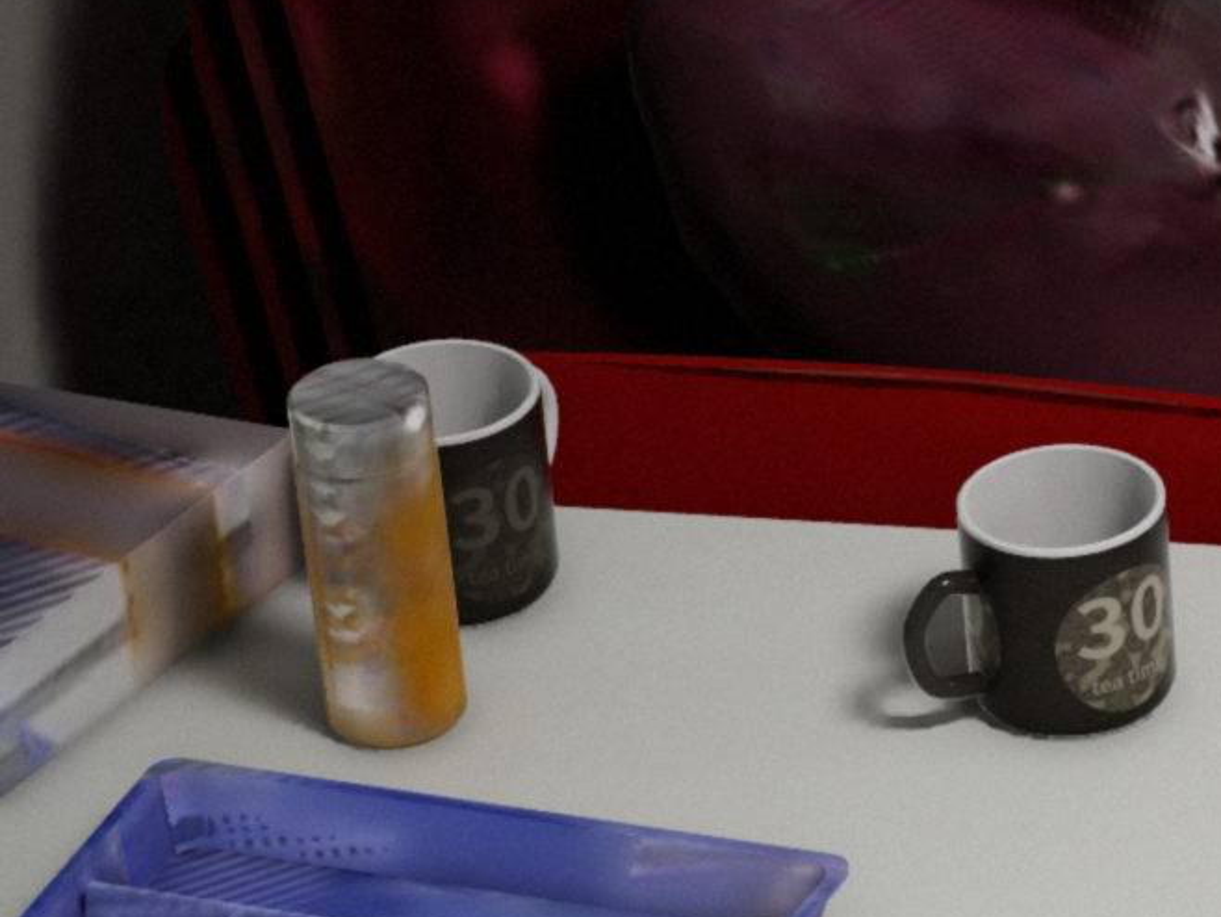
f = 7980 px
Width-wise, the black mug at (1054, 552) comes in at 0.10 meters.
The camera is separated from the black mug at (1054, 552) by 3.18 meters.
